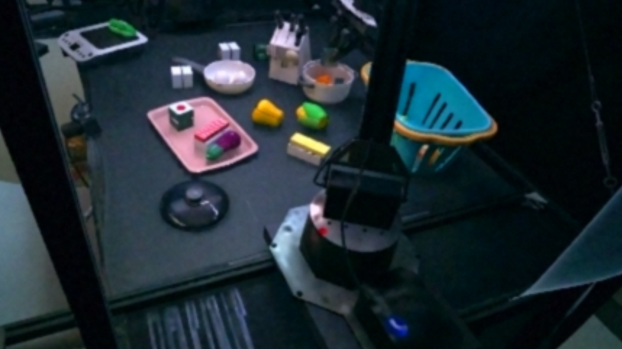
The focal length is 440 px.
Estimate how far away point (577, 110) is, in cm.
72.3
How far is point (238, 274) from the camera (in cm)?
62.0
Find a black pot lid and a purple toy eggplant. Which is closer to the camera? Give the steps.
Black pot lid: pixel (199, 194), depth: about 71.6 cm
Purple toy eggplant: pixel (225, 141), depth: about 82.2 cm
Depths: 71.6 < 82.2
Answer: black pot lid
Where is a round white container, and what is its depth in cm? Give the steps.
Pixel: (316, 93)
Opposite edges: (304, 67), (347, 94)
Span in the image = sqrt((347 - 304)^2 + (94 - 67)^2) = 51 px
True span: about 12.1 cm
Depth = focal length * true span / span in the image = 440 * 12.1 / 51 = 104.4 cm
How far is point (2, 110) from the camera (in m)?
0.174
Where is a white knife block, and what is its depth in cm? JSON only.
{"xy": [280, 64], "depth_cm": 103.1}
